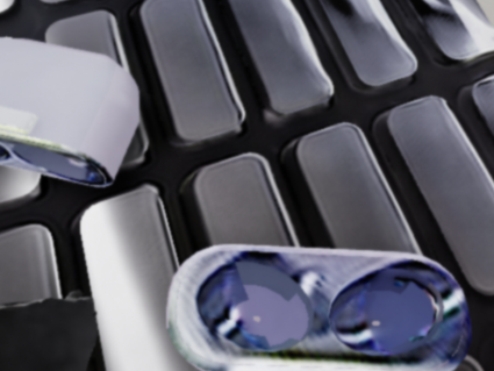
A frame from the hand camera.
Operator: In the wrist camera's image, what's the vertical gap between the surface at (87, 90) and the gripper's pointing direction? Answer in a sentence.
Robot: Jog 1.4 inches up.
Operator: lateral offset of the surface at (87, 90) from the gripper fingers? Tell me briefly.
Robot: Probably 2.5 inches left.
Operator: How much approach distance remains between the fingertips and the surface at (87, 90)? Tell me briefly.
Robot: Around 2.2 inches to go.
